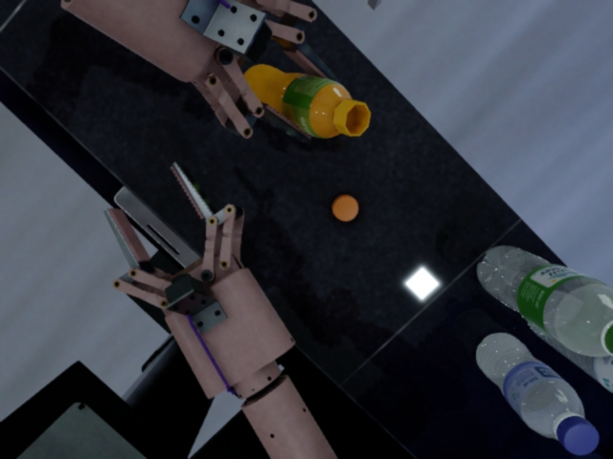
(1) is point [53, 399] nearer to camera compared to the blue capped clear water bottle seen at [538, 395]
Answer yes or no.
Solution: no
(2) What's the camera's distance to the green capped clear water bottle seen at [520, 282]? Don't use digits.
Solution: four hundred fifteen millimetres
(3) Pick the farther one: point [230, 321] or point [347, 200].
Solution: point [347, 200]
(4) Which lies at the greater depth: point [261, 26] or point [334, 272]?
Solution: point [334, 272]
